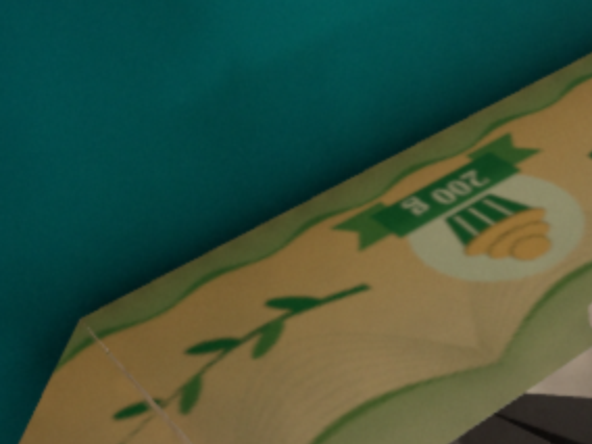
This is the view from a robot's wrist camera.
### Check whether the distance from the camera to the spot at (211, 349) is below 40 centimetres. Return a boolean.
true

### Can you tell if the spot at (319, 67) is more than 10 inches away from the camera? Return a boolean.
false

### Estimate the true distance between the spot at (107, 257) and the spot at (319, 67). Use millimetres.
53

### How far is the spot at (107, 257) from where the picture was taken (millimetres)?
202

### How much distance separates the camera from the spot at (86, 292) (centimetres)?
20.3

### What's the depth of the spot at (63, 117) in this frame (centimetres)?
18.8

